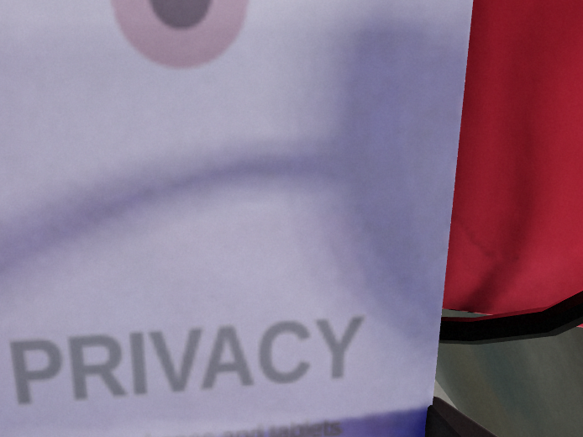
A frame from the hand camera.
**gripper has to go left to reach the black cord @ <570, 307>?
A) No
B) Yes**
A) No

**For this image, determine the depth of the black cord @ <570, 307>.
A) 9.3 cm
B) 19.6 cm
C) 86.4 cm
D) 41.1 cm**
A) 9.3 cm

